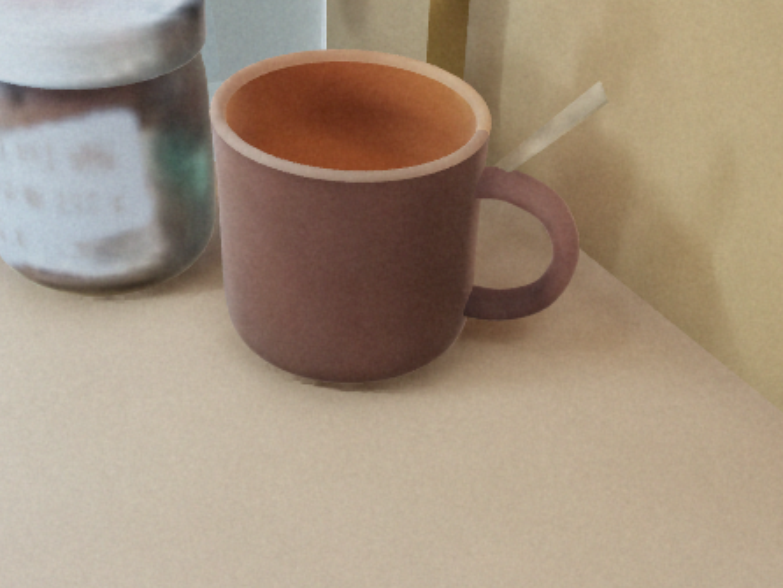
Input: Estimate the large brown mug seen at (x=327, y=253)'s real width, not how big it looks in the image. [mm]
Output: 116
